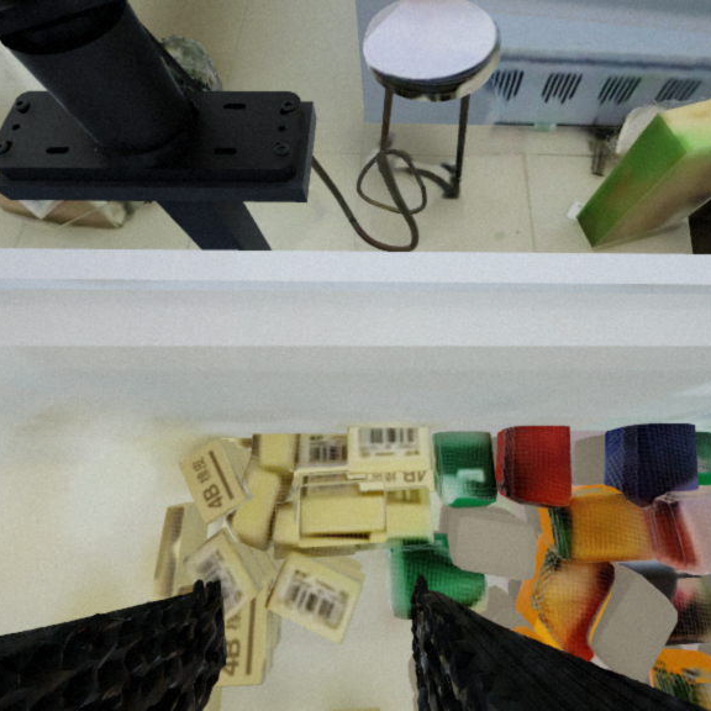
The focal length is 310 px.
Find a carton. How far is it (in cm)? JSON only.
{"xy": [670, 159], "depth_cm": 76.5}
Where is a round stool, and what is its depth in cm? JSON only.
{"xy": [404, 58], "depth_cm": 65.7}
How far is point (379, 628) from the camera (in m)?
0.133
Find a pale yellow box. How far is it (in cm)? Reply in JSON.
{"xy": [338, 516], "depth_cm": 11.4}
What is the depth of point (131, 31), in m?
0.160
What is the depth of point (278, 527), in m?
0.123
